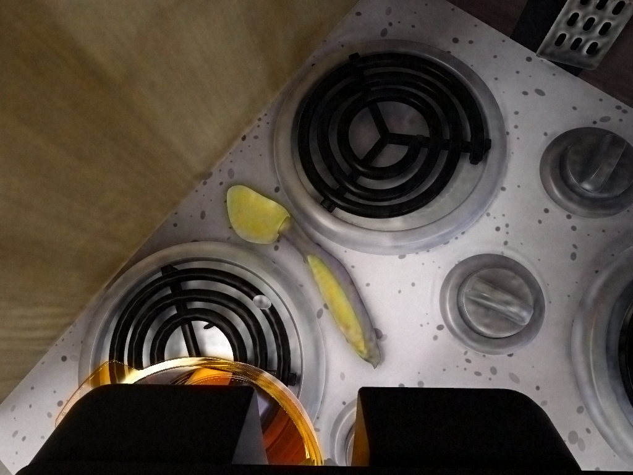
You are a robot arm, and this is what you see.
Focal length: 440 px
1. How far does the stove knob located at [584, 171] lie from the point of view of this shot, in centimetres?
Around 23.5 centimetres.
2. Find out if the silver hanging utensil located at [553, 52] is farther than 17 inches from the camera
no
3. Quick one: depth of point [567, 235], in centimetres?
24.0 centimetres or so.
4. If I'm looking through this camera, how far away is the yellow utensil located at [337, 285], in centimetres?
About 23.7 centimetres from the camera.
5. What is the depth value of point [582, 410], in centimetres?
21.8 centimetres, roughly.
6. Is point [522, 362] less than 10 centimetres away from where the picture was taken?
no
